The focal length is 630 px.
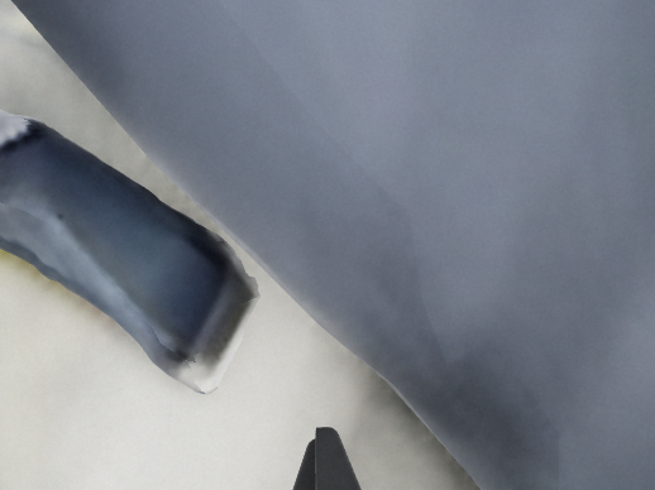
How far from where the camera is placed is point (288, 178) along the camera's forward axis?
115 mm

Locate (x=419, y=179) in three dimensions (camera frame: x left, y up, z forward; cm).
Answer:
(-1.5, 1.1, 10.5)

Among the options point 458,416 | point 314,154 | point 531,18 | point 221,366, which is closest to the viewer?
point 531,18

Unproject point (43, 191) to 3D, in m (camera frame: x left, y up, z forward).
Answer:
(0.087, 0.016, 0.192)

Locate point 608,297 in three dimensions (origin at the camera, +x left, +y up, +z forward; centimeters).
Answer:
(-4.9, -0.9, 11.2)

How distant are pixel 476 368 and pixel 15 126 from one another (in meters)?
0.171

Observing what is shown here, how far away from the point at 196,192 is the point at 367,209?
0.053 metres

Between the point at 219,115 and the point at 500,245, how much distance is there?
5.5 cm

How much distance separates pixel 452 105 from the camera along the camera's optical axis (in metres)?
0.097

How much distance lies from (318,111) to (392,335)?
54 mm

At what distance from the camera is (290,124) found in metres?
0.107

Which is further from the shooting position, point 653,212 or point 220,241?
point 220,241

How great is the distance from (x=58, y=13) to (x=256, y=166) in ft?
0.174

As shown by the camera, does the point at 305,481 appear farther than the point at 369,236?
No

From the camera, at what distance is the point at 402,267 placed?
0.118m

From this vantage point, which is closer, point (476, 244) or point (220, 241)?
point (476, 244)

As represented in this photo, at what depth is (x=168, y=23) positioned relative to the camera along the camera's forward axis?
106mm

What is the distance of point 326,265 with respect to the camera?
130 mm

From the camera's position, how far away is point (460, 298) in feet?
0.386

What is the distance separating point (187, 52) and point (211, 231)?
13.0cm

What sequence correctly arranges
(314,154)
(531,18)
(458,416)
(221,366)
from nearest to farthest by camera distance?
(531,18) → (314,154) → (458,416) → (221,366)

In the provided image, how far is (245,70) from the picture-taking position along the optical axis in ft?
0.341

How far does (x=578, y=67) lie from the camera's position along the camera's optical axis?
92 mm
